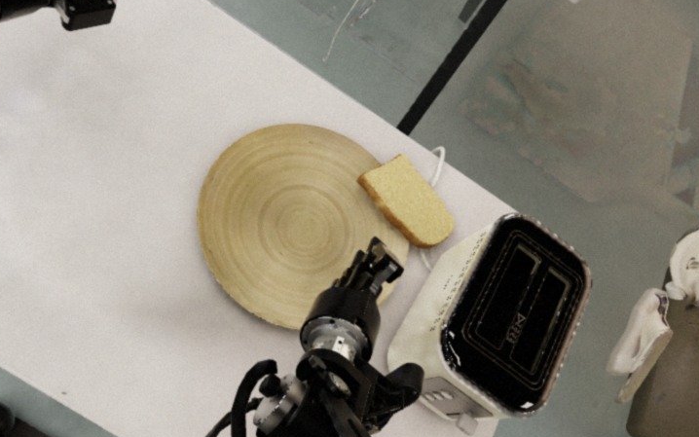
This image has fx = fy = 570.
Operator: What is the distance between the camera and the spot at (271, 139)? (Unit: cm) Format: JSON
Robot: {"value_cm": 82.4}
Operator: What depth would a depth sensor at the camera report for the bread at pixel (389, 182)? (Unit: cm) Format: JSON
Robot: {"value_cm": 83.1}
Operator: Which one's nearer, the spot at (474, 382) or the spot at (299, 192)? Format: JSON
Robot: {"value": "spot at (474, 382)"}
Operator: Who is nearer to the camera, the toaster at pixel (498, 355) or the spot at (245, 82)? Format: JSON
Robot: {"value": "toaster at pixel (498, 355)"}
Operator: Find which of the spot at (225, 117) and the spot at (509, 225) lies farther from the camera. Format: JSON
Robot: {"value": "spot at (225, 117)"}
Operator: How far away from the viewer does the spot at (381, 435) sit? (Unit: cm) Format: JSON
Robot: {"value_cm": 75.2}
